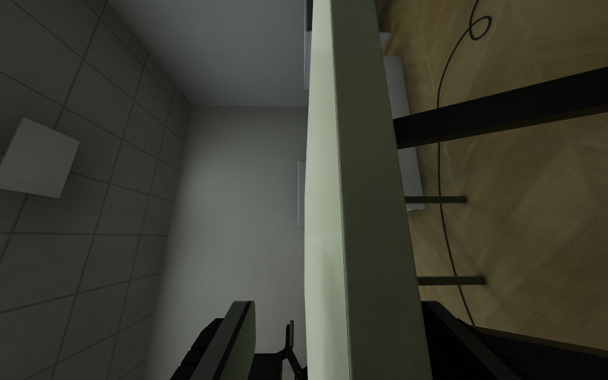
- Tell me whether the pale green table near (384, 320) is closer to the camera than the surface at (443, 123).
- Yep.
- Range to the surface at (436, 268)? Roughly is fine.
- Approximately 102 cm.
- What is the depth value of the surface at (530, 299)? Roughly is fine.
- Approximately 60 cm.
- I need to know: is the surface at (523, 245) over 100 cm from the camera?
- Nope.
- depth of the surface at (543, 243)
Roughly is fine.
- Approximately 57 cm.
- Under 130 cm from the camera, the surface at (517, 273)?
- Yep.
